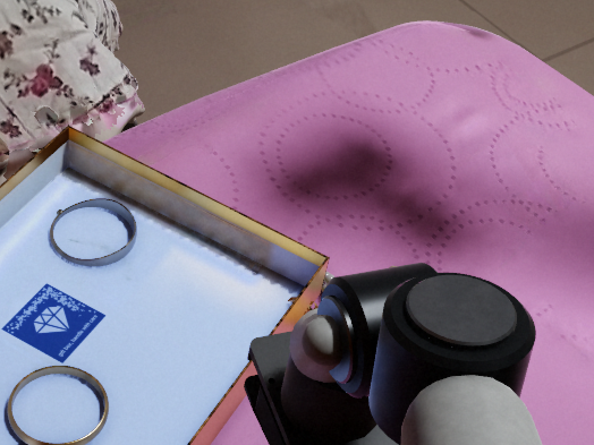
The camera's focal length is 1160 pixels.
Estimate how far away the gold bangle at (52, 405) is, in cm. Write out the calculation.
Physical span ≈ 6.5 cm
Edges: (8, 405), (108, 405)
Apparent span = 108 - 8 = 100 px
Distance = focal length · physical span / apparent span = 1160 · 6.5 / 100 = 75.4 cm
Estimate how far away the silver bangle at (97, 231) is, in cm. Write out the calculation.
Physical span ≈ 6.5 cm
Edges: (52, 243), (135, 222)
Apparent span = √((135 - 52)² + (243 - 222)²) = 86 px
Distance = focal length · physical span / apparent span = 1160 · 6.5 / 86 = 87.7 cm
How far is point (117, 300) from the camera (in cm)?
84.1
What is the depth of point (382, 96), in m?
1.053
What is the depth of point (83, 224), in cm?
88.8
